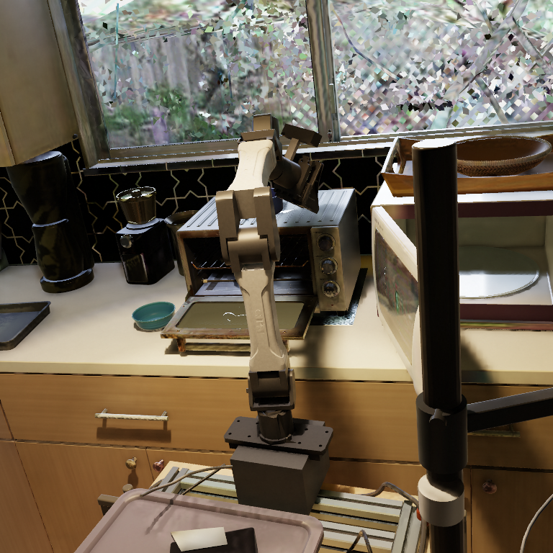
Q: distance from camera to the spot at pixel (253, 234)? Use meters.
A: Approximately 1.05 metres
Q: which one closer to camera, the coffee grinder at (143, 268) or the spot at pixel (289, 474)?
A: The spot at pixel (289, 474)
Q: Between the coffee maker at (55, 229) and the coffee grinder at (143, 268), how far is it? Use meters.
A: Approximately 0.30 metres
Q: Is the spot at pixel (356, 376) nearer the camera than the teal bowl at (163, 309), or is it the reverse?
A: The spot at pixel (356, 376)
